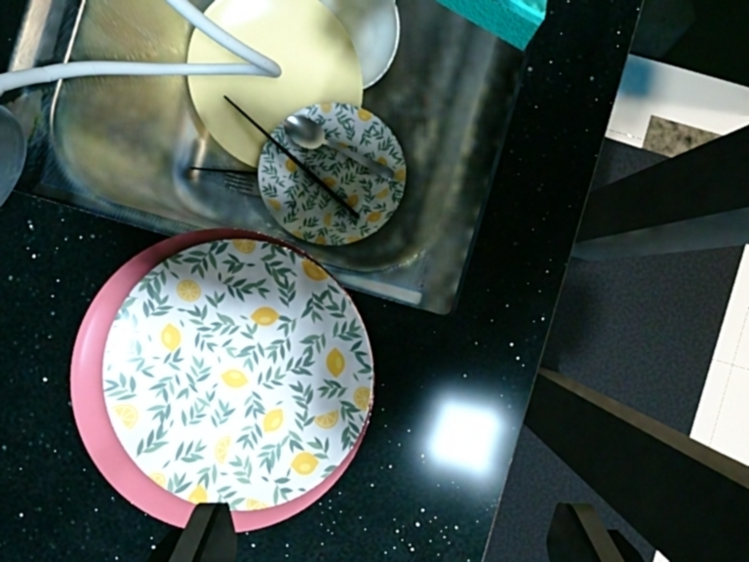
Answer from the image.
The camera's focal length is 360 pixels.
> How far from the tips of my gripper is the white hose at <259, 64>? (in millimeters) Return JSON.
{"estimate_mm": 344}
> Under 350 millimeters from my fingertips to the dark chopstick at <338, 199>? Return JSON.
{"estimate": false}
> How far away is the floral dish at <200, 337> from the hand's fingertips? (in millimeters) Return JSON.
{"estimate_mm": 227}
